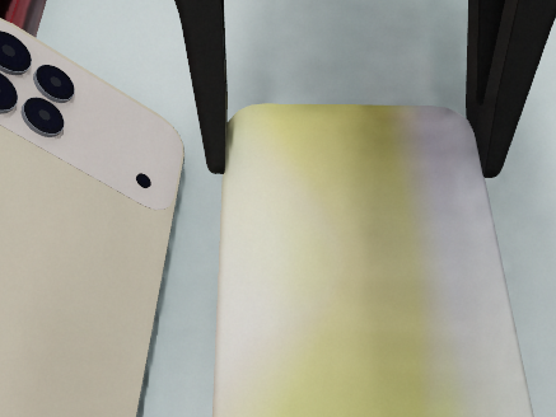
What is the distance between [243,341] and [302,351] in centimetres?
1.0

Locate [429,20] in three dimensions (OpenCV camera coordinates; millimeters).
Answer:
(59, -72, 370)

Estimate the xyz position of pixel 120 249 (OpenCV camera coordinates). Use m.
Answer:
(-0.045, 0.012, 0.261)

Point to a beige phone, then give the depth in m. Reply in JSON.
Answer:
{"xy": [26, 206], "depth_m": 0.247}

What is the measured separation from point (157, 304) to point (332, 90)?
0.389 feet

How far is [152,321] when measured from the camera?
25.4cm

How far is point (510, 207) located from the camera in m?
0.299

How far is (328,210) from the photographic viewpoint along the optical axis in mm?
182

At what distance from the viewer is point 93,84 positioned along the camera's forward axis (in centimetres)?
29.2

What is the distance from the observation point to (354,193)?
185 mm

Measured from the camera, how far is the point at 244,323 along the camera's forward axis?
162 millimetres

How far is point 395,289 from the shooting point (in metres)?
0.168

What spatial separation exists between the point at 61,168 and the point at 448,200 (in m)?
0.125

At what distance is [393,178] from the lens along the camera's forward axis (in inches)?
7.42
